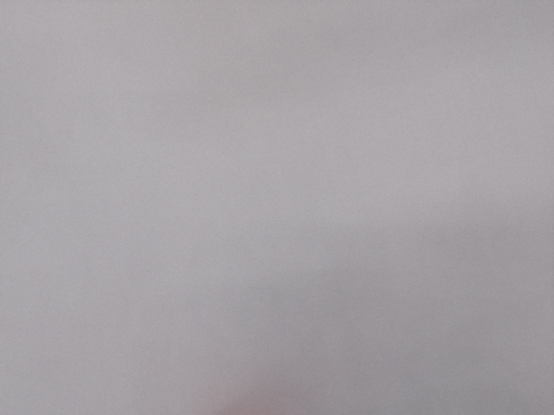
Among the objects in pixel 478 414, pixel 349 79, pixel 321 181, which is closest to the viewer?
pixel 478 414

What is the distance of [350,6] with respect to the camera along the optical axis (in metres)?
0.25

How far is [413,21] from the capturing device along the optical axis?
0.24 m

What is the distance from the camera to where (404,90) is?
0.744 feet

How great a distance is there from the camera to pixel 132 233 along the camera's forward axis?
19.5 centimetres

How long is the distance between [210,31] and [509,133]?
0.13 metres

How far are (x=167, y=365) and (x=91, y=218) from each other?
2.35 inches

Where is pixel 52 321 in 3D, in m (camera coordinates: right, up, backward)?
(-0.073, -0.037, -0.181)

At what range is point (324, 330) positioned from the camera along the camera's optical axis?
18.3 centimetres

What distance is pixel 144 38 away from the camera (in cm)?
23.4

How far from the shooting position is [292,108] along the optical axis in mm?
221

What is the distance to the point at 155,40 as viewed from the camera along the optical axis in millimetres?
234

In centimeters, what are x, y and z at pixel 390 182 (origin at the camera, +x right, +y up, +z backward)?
(4.3, 0.9, -20.8)

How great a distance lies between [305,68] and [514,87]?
0.09m

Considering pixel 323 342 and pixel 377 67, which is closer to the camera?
pixel 323 342

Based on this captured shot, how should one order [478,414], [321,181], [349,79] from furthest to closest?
1. [349,79]
2. [321,181]
3. [478,414]

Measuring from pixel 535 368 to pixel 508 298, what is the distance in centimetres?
2.4

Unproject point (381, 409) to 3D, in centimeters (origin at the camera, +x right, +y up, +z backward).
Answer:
(3.3, -6.3, -17.3)

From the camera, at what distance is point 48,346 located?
0.18 metres

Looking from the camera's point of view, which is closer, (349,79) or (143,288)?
(143,288)

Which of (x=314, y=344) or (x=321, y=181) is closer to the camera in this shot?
(x=314, y=344)

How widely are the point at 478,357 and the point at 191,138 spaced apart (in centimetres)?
12.9

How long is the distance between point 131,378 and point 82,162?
82mm
